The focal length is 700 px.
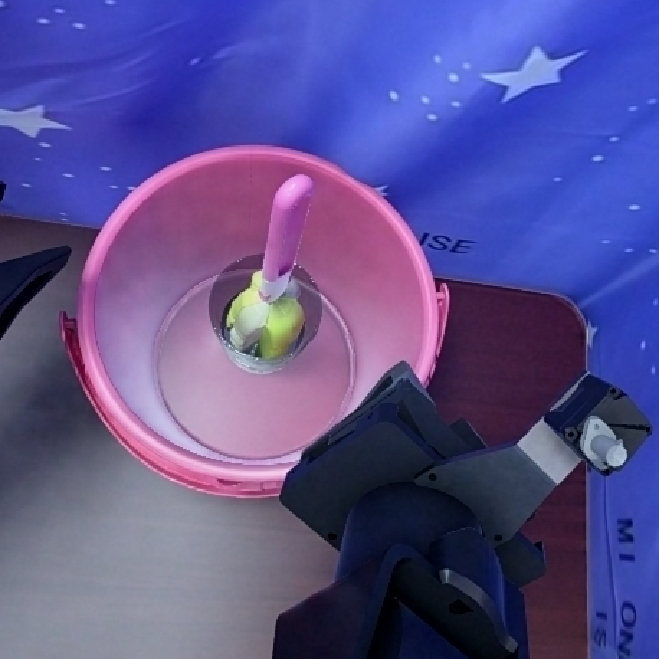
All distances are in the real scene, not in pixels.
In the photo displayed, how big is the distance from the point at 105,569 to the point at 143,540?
3.2 centimetres

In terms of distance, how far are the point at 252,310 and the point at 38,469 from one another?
0.215 metres

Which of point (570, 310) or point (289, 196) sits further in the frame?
point (570, 310)

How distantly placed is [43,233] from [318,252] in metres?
0.235

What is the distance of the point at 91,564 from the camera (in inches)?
20.96

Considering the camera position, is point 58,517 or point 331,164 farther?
point 58,517

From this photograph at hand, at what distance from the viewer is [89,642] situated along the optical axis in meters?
0.518

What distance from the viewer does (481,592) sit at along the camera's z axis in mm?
234

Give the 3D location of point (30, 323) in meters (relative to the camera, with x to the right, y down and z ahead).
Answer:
(-0.236, -0.005, 0.574)

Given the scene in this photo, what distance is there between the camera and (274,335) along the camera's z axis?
49.0 centimetres

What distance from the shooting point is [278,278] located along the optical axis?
16.23 inches

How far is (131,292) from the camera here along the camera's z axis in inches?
18.66

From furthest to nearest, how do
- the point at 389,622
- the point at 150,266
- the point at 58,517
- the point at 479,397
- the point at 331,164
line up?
the point at 479,397, the point at 58,517, the point at 150,266, the point at 331,164, the point at 389,622

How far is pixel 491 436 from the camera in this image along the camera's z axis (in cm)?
59.9

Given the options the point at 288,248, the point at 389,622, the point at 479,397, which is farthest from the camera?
the point at 479,397

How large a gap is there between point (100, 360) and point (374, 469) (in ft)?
0.627

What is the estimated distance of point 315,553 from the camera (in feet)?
1.820

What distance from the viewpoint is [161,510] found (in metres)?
0.549

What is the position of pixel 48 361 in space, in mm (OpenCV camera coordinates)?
(-220, 25, 568)

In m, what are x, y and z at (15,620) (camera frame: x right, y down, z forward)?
(-0.223, 0.208, 0.516)

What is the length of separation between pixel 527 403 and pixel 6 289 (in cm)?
44.2

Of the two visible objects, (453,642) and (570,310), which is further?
(570,310)

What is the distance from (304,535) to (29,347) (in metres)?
0.262
